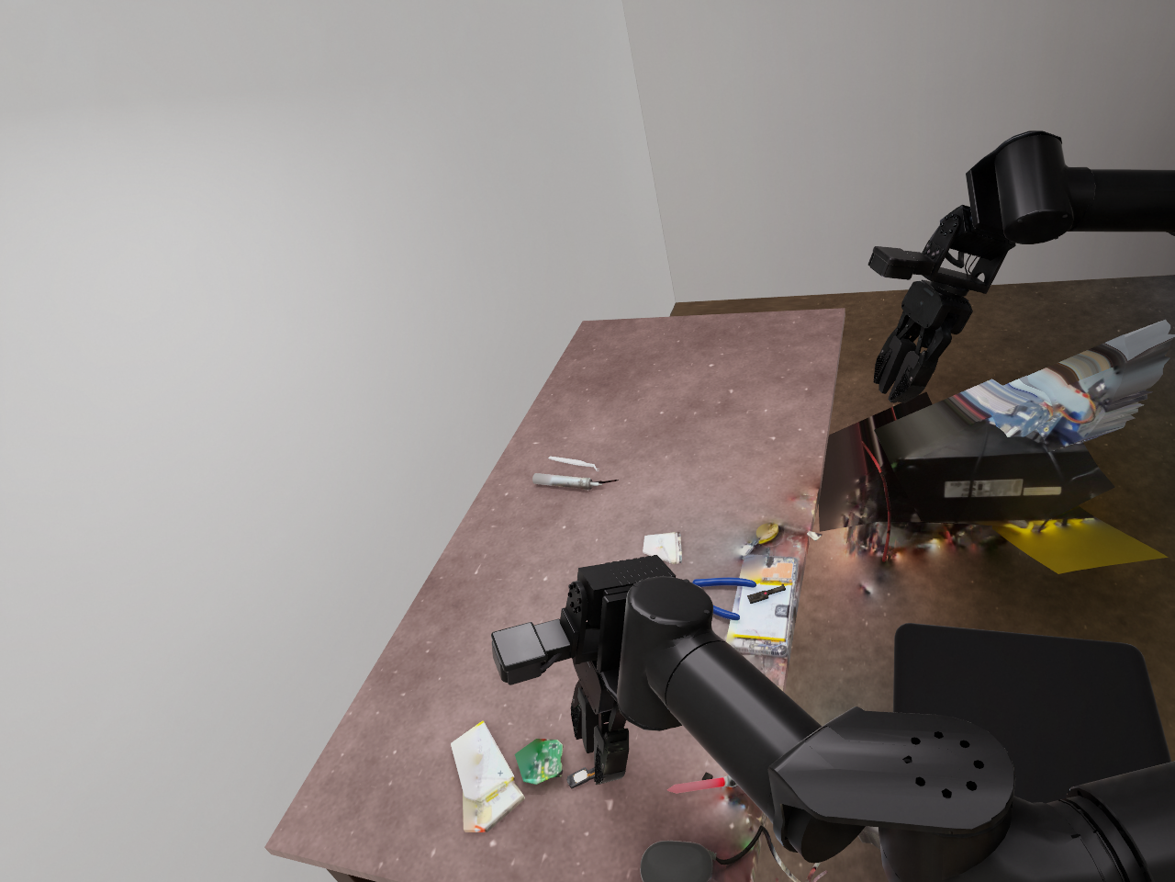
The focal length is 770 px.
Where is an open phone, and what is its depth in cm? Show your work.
Location: (754, 624)
Opposite edges: (734, 599), (792, 607)
Size in the image = sqrt((792 - 734)**2 + (607 - 599)**2) = 59 px
Physical size ~ 7.6 cm
Depth = focal length * physical size / size in the image = 770 * 7.6 / 59 = 99.2 cm
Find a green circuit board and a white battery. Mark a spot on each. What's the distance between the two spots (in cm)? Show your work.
Green circuit board: at (530, 763), depth ~ 91.3 cm
White battery: at (472, 755), depth ~ 94.5 cm
Difference in the image plane ~ 7.3 cm
Depth difference = 94.5 - 91.3 = 3.2 cm
Distance = sqrt(difference in the image plane**2 + depth difference**2) = sqrt(7.3**2 + 3.2**2) = 8.0 cm
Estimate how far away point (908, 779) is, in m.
0.461
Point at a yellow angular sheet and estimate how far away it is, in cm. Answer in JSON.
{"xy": [1073, 549], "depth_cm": 147.0}
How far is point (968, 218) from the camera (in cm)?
102.4
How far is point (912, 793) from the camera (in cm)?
45.5
